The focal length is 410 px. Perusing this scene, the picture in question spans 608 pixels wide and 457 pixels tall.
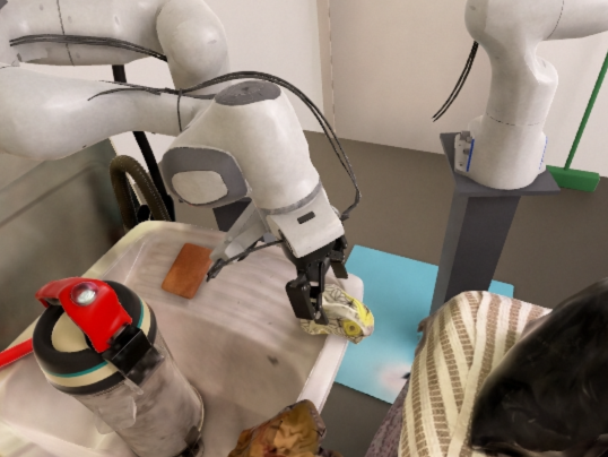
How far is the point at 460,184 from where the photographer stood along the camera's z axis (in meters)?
0.860

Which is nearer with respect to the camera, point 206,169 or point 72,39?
point 206,169

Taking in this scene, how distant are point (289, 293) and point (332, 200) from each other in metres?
1.519

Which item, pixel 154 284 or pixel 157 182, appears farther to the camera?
pixel 157 182

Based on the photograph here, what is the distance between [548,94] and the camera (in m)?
0.711

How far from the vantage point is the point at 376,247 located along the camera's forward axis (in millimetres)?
1779

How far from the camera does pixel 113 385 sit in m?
0.562

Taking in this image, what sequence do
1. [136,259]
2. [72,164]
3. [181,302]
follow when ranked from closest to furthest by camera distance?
1. [181,302]
2. [136,259]
3. [72,164]

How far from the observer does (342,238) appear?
2.060 feet

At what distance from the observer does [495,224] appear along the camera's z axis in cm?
97.7

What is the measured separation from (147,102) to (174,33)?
0.154 m

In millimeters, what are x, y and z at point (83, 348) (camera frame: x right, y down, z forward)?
(-284, 154, 531)

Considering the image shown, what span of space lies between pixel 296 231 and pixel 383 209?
154.1 cm

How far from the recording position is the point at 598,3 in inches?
23.75

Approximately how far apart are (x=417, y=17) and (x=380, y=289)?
4.013 ft

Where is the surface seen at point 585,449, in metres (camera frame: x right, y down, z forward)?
(0.332, 0.259, 0.486)

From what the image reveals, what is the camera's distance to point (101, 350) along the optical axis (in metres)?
0.524
